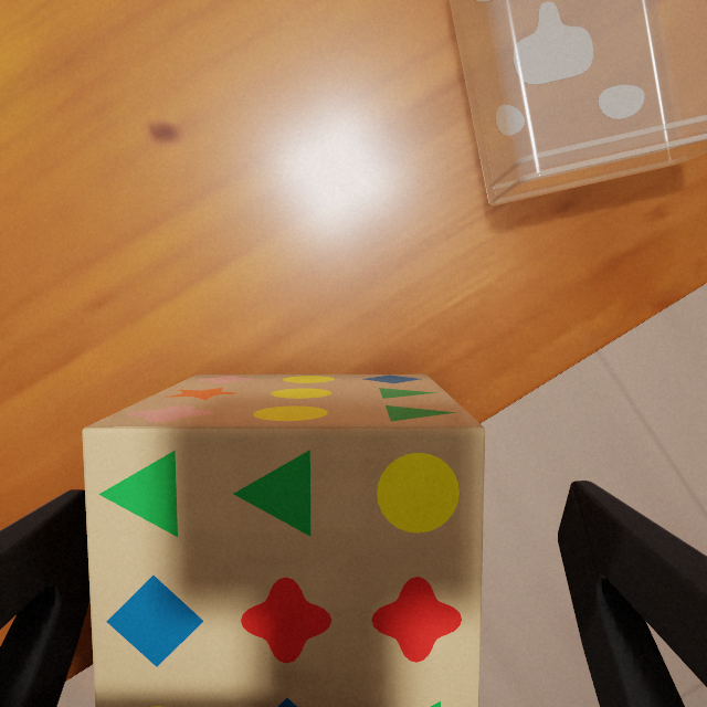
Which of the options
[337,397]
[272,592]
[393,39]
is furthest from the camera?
[393,39]

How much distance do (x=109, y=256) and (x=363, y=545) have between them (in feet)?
0.30

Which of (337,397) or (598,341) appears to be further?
(598,341)

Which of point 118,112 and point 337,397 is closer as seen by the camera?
point 337,397

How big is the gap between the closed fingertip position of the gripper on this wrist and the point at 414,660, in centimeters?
2.7

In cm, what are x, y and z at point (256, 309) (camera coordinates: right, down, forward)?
(-2.3, -1.0, 12.6)

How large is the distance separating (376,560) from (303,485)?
1.5 centimetres

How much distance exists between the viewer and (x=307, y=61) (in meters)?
0.12

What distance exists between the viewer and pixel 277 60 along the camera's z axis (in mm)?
121

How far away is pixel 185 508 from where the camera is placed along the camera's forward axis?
74mm

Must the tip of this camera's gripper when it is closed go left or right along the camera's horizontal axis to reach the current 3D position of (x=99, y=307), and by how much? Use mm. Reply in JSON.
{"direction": "left", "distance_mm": 54}

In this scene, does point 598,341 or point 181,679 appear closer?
point 181,679

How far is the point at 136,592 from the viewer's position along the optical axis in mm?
75

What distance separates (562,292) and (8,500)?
0.14m

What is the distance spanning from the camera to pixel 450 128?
12.3cm

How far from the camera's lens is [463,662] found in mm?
77

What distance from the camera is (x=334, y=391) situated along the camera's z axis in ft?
0.34

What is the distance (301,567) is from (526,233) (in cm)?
9.0

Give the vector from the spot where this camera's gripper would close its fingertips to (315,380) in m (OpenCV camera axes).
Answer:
(-0.004, -0.022, 0.023)

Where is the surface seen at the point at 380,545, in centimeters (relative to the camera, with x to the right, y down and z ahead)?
(0.4, 2.6, 7.5)

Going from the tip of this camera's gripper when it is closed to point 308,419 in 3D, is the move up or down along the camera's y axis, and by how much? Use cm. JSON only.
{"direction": "up", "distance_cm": 1.8}

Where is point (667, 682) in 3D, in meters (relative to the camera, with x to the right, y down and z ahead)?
(0.043, 0.045, 0.074)

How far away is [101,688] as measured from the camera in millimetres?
77

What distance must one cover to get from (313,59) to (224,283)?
54mm

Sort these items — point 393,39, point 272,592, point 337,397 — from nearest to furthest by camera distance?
point 272,592 → point 337,397 → point 393,39

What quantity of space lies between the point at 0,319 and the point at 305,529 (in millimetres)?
97

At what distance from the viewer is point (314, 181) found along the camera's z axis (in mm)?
124
